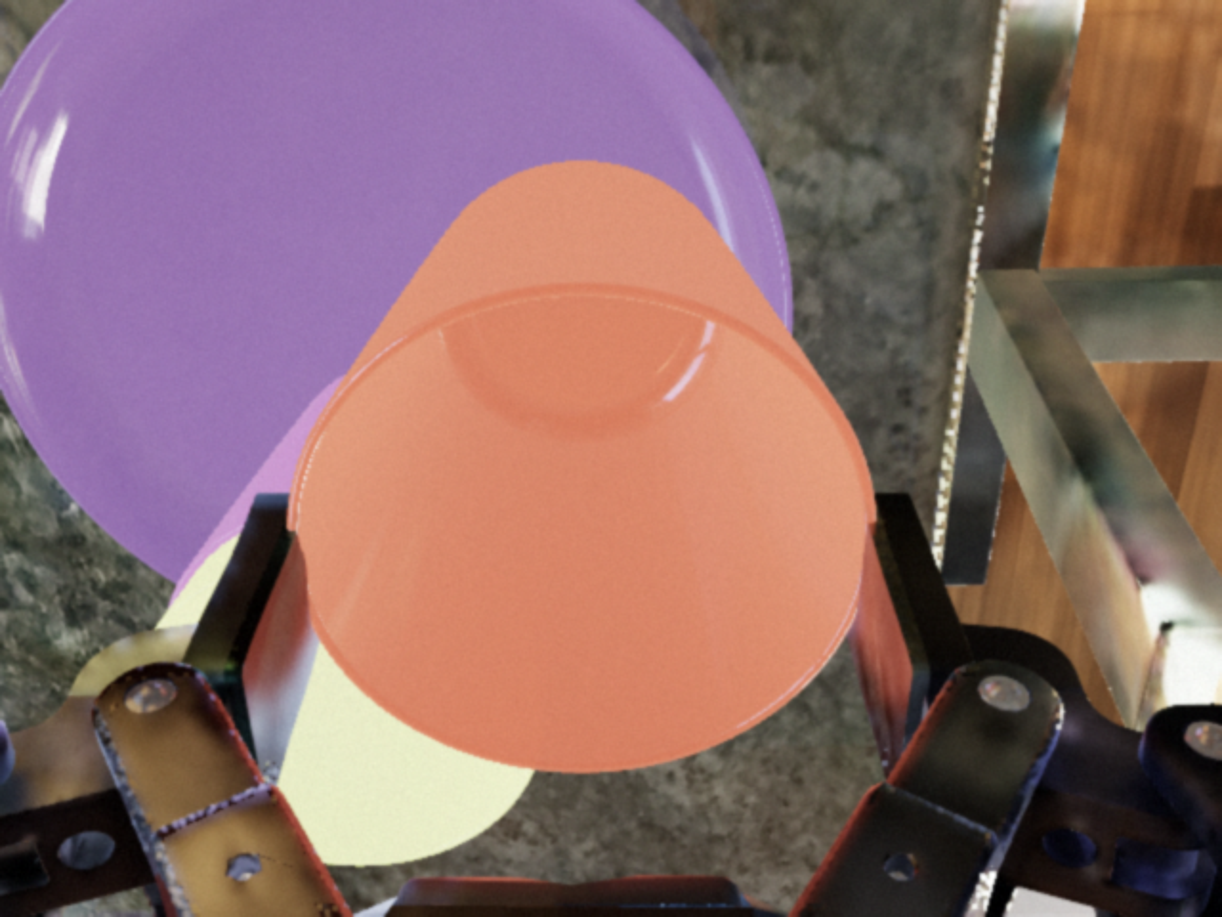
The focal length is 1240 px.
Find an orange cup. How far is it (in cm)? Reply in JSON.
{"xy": [692, 497], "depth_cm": 21.9}
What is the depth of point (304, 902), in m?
0.101
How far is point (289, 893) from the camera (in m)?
0.102
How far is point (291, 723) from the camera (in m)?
0.156
